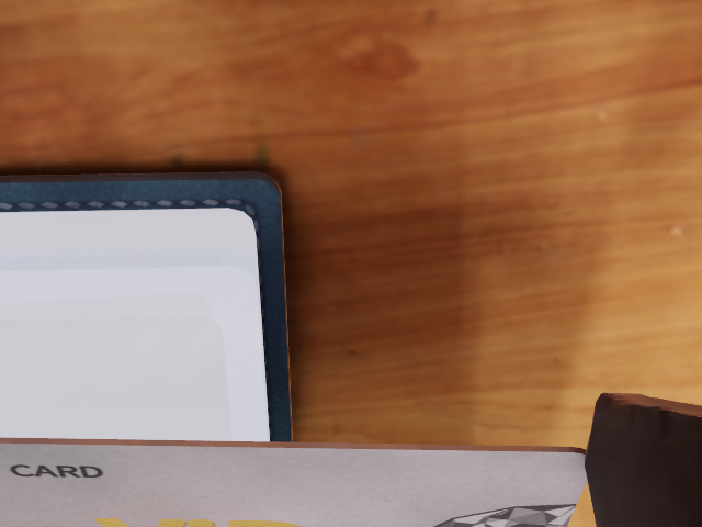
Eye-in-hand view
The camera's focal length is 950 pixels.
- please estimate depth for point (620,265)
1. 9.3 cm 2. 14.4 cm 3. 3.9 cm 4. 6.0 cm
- 2. 14.4 cm
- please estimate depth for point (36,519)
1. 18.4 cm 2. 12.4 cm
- 2. 12.4 cm
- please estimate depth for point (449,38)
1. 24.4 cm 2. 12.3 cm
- 2. 12.3 cm
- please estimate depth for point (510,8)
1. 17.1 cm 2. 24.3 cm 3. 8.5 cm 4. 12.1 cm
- 4. 12.1 cm
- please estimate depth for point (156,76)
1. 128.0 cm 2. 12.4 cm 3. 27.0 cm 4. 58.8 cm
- 2. 12.4 cm
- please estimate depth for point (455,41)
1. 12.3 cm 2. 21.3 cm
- 1. 12.3 cm
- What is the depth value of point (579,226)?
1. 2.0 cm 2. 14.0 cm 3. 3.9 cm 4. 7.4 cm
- 2. 14.0 cm
